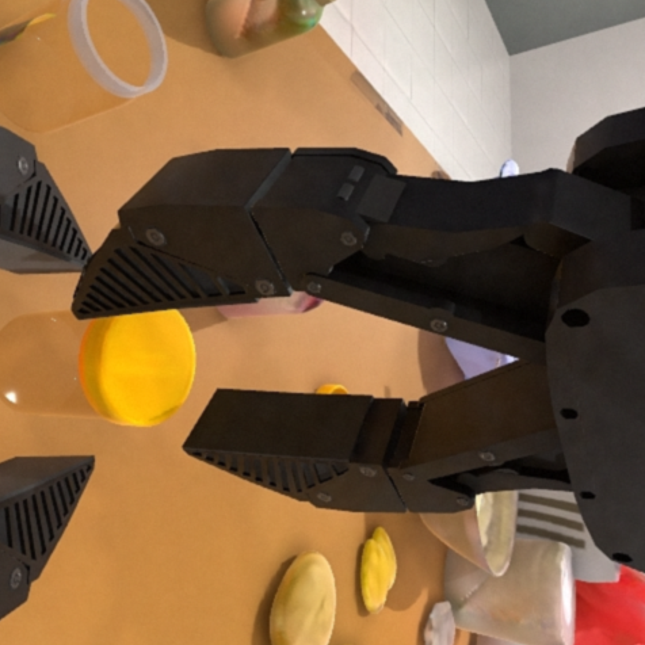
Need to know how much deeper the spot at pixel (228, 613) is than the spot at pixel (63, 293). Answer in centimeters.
8.3 cm
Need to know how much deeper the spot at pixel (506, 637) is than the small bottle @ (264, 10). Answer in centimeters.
28.8 cm
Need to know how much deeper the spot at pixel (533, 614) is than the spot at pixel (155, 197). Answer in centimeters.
44.6 cm
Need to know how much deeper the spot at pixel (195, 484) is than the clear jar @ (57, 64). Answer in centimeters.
11.5 cm
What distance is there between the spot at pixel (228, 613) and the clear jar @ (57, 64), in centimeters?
28.6 cm
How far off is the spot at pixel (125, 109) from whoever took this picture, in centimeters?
27.6 cm
